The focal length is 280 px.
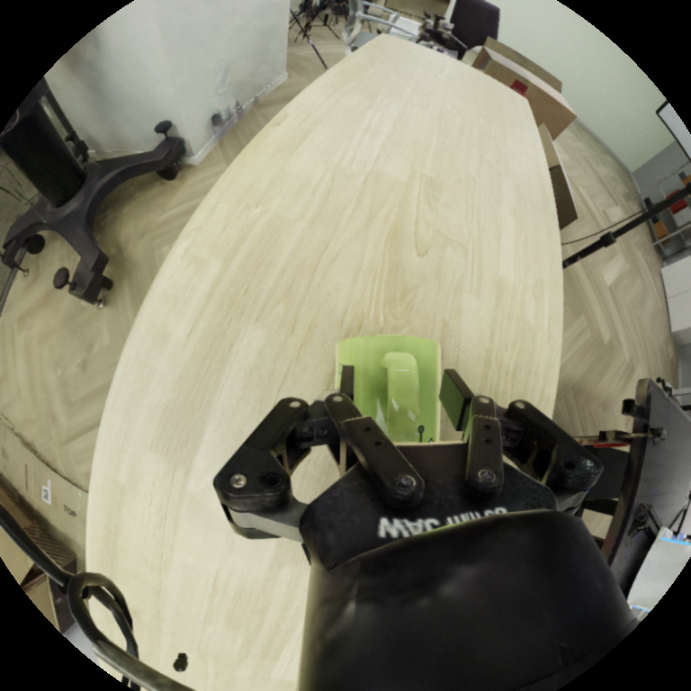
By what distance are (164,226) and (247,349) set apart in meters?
1.103

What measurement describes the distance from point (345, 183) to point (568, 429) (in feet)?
5.097

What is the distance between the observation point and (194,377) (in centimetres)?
23.6

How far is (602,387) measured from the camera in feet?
3.938

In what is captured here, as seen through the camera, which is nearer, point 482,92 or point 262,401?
point 262,401

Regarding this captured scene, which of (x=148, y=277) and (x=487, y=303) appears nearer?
(x=487, y=303)

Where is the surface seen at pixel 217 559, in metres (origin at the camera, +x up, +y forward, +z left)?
(-0.217, 0.203, 0.130)

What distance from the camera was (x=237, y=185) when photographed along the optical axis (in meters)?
0.280

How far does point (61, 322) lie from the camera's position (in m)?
0.784

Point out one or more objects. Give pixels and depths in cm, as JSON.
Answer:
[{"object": "grey chair", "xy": [360, 38], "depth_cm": 83.7}]

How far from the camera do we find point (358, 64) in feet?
1.264

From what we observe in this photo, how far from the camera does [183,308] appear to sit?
24.6 cm

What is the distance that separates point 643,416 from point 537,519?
1.756 ft

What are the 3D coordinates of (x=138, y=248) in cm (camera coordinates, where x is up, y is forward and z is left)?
(41.1, 90.8, 88.2)

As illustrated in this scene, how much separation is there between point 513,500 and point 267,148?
41.8cm

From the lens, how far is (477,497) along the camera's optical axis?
6.6cm

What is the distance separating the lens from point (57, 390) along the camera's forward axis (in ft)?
2.404

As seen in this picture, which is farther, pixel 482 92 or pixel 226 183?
pixel 482 92
